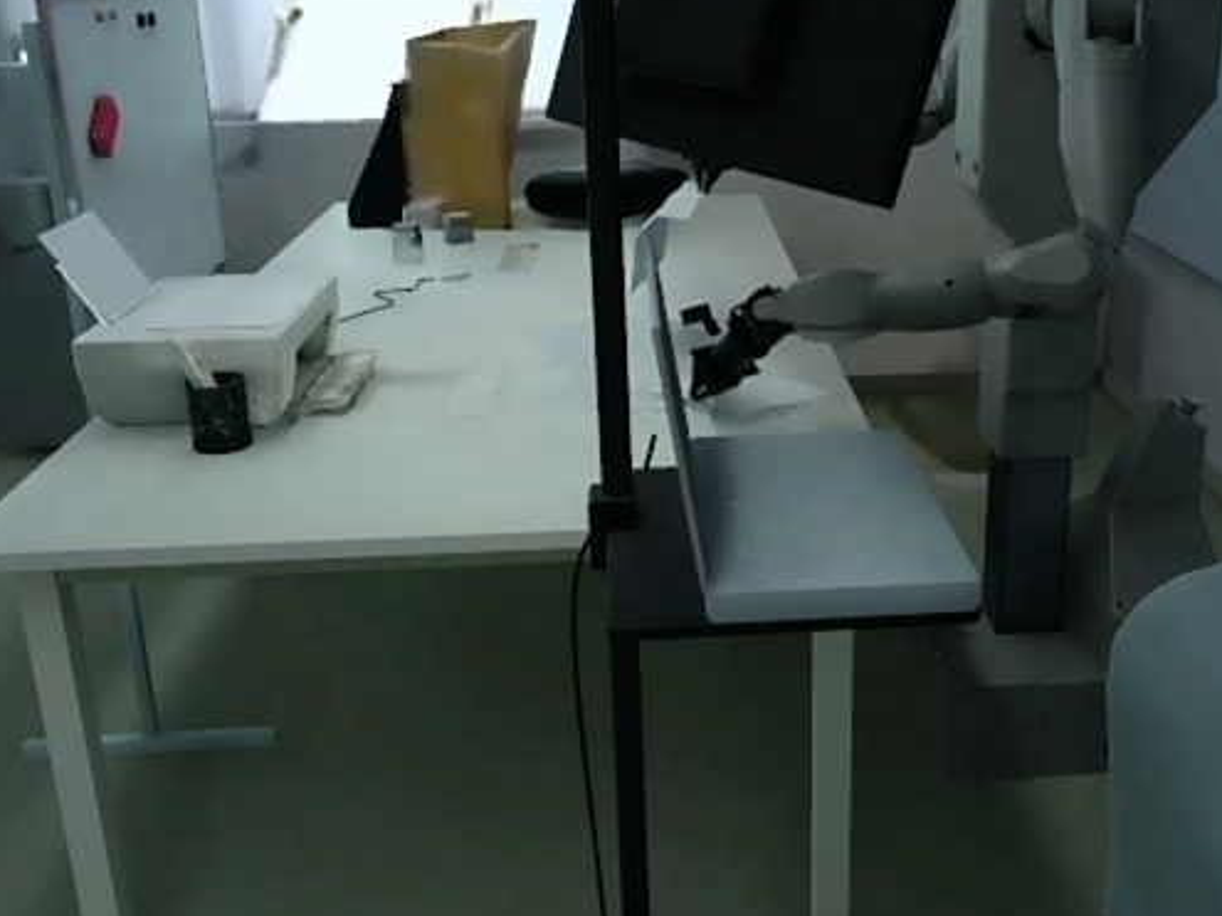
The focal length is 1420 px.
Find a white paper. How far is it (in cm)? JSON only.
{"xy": [102, 250], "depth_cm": 225.2}
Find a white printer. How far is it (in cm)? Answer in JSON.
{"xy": [129, 396], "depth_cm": 208.5}
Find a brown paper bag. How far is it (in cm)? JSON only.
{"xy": [445, 176], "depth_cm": 356.4}
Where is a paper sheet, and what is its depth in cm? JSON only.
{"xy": [756, 386], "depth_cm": 232.6}
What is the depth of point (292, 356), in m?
2.15
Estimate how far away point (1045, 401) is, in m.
2.43
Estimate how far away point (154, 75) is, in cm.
275.3
